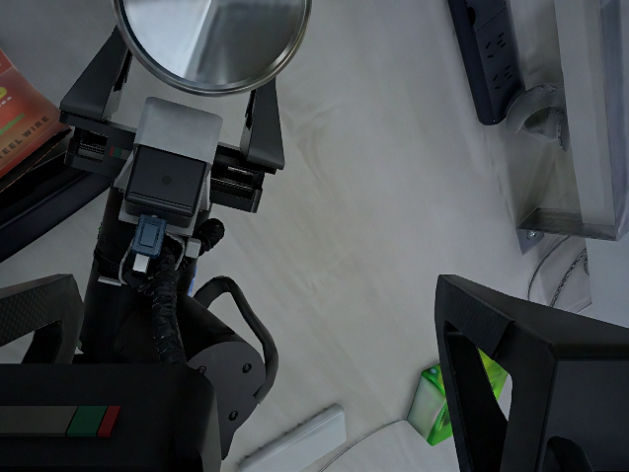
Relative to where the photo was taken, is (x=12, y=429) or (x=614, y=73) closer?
(x=12, y=429)

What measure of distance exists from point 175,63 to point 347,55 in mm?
377

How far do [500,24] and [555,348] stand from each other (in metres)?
0.615

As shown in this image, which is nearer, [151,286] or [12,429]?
[12,429]

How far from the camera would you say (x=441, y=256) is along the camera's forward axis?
2.707 ft

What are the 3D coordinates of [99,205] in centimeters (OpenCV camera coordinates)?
(-16.9, -2.4, 52.7)

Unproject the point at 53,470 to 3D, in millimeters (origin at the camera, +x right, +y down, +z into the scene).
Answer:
(-30, 27, 78)

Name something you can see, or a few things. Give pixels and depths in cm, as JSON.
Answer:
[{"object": "metal bracket", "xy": [572, 226], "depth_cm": 78.1}, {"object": "white power bank", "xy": [308, 437], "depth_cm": 83.2}]

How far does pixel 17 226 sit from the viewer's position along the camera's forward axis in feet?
1.472

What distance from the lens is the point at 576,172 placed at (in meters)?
0.706

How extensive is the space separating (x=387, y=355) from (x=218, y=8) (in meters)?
0.691

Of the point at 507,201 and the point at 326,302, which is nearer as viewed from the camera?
the point at 326,302

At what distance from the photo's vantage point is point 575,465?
8.1cm

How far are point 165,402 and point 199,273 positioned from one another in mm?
539

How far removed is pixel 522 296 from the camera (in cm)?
99.5

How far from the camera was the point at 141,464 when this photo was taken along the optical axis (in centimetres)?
7.8

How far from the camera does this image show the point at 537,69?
0.748 meters

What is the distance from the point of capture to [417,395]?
0.947 m
